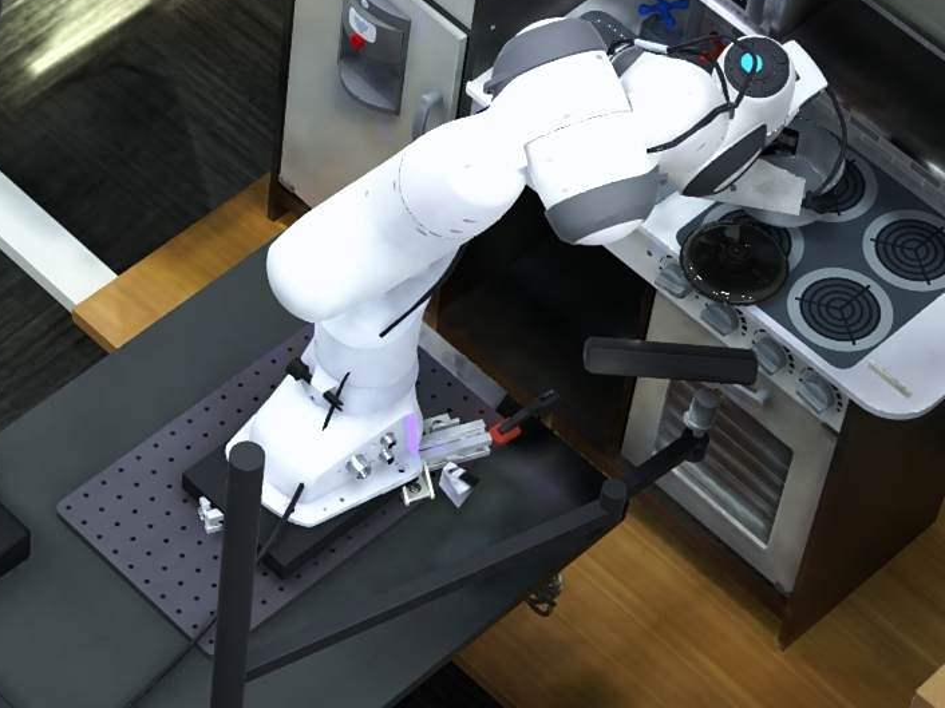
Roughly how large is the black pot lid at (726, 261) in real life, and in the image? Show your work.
Real size ≈ 12.4 cm
Opposite edges: (680, 249), (788, 277)
Apparent size = √((788 − 680)² + (277 − 249)²) = 112 px
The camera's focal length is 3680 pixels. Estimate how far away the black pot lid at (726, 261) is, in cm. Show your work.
Depth = focal length × real size / apparent size = 3680 × 12.4 / 112 = 407.4 cm
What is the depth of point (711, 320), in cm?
415.0
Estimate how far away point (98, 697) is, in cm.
385.4
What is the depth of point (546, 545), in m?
3.691
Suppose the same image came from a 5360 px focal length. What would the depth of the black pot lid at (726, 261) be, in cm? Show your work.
Depth = focal length × real size / apparent size = 5360 × 12.4 / 112 = 593.4 cm
